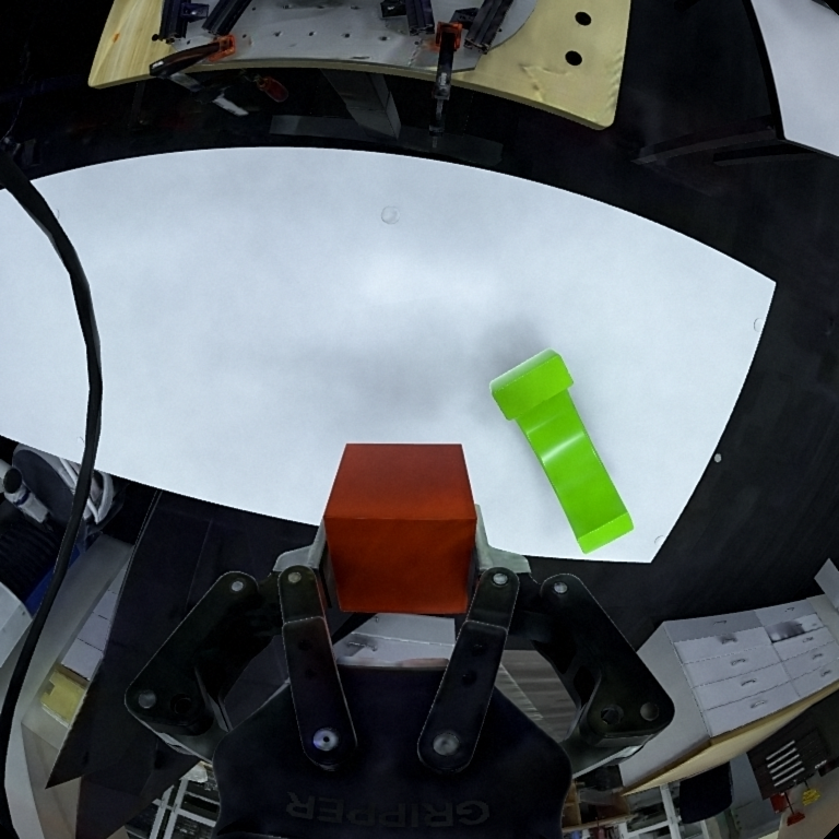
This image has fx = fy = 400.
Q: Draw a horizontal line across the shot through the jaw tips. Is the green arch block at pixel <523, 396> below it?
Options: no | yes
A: no
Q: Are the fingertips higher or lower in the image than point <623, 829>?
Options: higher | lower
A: higher
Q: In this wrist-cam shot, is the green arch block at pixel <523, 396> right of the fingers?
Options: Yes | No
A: Yes
